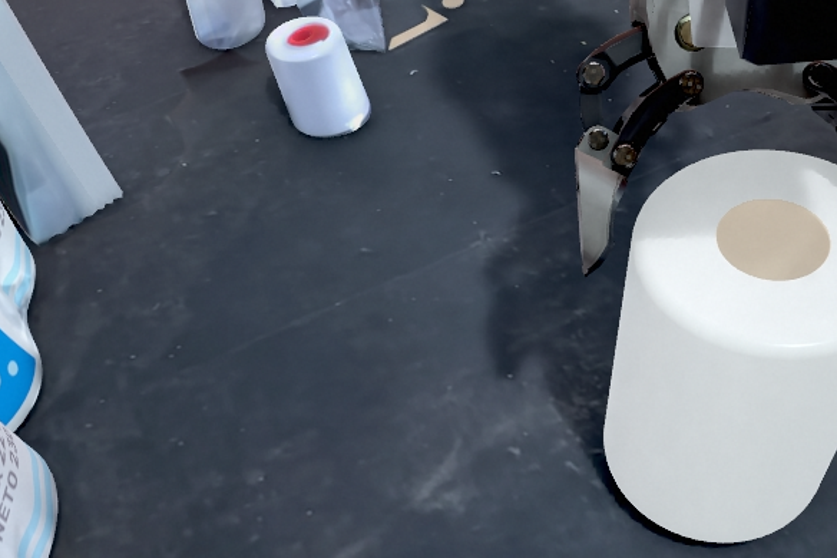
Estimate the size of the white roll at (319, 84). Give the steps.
Actual span ≈ 8.7 cm
Opposite edges: (293, 19), (339, 134)
Apparent span = √((339 - 293)² + (134 - 19)²) = 124 px
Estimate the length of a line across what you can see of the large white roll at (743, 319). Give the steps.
Actual span ≈ 17.0 cm
Opposite edges: (646, 517), (822, 159)
Apparent span = √((822 - 646)² + (517 - 159)²) = 399 px
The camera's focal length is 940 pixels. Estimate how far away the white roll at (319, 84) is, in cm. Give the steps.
Depth = focal length × actual span / apparent span = 940 × 8.7 / 124 = 66.0 cm
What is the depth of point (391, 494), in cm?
46.1
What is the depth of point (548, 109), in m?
0.65
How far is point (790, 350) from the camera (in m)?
0.31
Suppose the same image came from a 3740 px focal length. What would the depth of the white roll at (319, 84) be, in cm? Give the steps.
Depth = focal length × actual span / apparent span = 3740 × 8.7 / 124 = 262.4 cm
